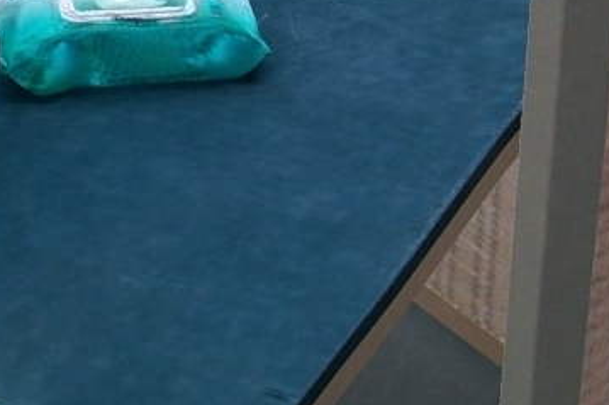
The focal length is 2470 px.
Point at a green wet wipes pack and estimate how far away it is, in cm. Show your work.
Position in the image: (80, 31)
Edges: (0, 43), (256, 20)
Apparent size = √((256 − 0)² + (43 − 20)²) = 257 px
True size ≈ 19.4 cm
Depth = focal length × true size / apparent size = 2470 × 19.4 / 257 = 186.5 cm
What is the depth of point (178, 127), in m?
1.815
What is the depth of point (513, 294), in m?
0.872
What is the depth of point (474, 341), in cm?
272.5
